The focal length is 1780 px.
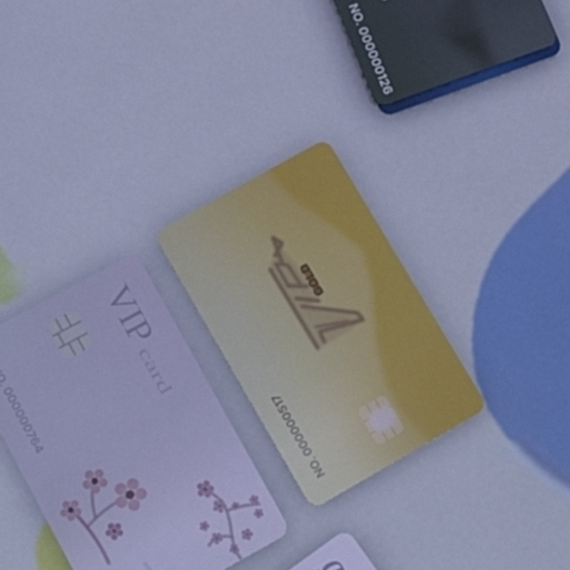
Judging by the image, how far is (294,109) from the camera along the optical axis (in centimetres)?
49.4

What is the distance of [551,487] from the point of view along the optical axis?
47.4 centimetres

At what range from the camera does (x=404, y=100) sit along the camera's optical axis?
0.493m

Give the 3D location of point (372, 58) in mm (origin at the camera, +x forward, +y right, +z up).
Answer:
(492, 24, 63)

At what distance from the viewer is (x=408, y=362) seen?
47.8 centimetres

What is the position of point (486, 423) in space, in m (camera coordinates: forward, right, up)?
(0.477, 0.054, -0.037)

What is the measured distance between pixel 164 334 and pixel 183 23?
8.9cm

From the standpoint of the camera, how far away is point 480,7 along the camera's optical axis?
1.627 feet

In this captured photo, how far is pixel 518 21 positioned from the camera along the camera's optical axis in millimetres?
495

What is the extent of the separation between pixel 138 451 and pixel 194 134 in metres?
0.089

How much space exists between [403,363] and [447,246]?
35mm

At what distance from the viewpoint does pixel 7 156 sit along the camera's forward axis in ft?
1.606

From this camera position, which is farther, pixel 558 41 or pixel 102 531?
pixel 558 41

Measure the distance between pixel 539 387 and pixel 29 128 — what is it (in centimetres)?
15.6

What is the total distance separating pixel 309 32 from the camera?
49.9 cm
